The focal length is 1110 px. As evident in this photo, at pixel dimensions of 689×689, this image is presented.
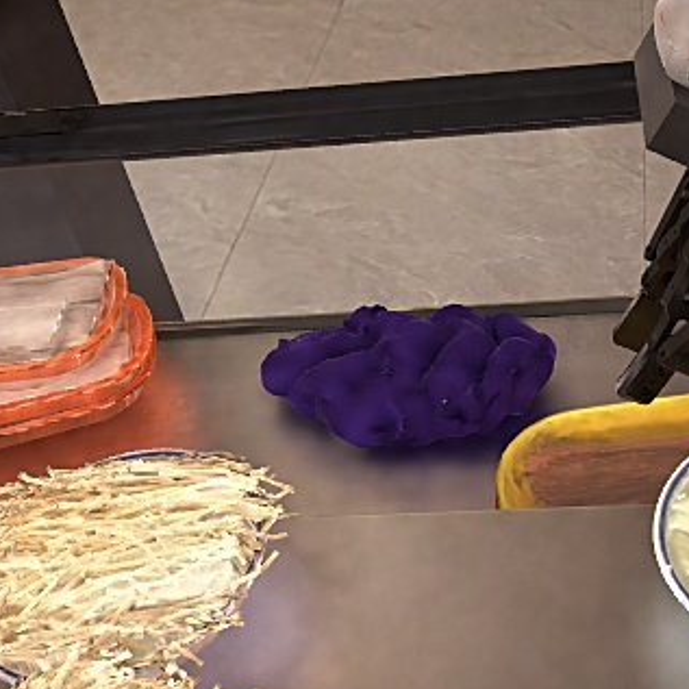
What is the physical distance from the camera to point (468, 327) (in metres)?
0.75

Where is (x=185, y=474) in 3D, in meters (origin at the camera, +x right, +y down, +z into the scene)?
(-0.072, 0.061, 0.525)

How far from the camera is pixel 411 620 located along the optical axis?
1.628 feet

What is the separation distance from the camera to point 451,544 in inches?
20.75

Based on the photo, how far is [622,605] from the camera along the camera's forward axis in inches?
18.74

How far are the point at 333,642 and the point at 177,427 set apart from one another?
33.1 centimetres

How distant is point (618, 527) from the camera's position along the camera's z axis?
0.51m

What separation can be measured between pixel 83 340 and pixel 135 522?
11.85 inches

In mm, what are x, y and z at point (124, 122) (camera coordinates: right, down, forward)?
(-143, -146, 785)

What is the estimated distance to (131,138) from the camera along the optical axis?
0.77 m

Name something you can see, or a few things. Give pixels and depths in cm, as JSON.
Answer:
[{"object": "purple cloth", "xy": [442, 390], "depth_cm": 70.9}]

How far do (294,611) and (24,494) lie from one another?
140 mm

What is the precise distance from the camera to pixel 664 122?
1.563ft

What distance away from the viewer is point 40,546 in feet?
1.69

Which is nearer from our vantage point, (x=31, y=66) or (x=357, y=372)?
(x=357, y=372)

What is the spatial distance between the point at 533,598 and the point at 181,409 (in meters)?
0.39
